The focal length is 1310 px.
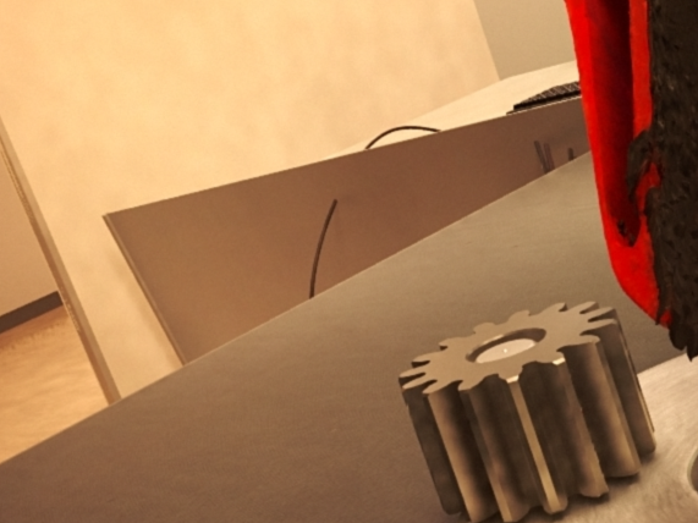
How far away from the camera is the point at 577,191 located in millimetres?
557

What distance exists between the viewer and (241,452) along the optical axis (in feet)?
1.175

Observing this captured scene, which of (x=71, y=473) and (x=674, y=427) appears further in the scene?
(x=71, y=473)

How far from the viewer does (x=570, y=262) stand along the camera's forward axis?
438 mm

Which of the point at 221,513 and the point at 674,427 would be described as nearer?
the point at 674,427

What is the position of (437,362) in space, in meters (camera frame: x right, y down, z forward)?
(0.016, 0.019, 0.246)

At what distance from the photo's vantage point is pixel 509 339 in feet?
0.816

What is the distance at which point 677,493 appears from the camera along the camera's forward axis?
21.9cm

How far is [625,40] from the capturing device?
0.615 ft

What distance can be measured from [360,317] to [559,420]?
244 mm

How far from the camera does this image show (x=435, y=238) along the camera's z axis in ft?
1.848

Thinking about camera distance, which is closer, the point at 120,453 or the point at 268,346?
the point at 120,453

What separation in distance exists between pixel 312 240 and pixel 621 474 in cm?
174.2

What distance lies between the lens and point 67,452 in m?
0.425

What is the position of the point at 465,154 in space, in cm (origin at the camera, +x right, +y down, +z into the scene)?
(14.8, -13.7, 167.1)

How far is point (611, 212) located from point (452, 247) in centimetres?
35.9

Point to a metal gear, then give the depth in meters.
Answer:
[472, 436], 0.233 meters

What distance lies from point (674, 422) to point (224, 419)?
0.588ft
